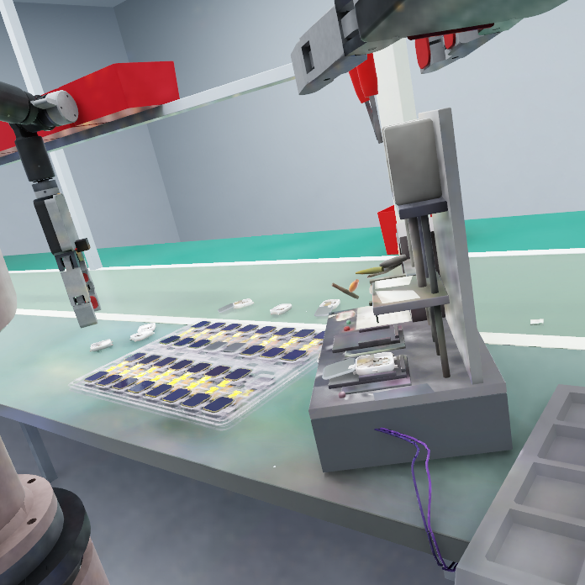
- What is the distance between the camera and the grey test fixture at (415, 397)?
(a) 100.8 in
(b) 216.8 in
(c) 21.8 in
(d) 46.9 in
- (c) 21.8 in
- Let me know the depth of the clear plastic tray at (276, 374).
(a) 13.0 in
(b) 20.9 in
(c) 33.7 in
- (c) 33.7 in
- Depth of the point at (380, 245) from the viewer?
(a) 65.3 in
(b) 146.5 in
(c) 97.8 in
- (a) 65.3 in
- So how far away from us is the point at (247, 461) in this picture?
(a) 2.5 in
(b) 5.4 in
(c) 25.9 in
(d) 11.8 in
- (c) 25.9 in
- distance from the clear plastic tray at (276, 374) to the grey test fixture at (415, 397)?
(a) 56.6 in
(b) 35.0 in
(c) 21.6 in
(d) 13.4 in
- (d) 13.4 in
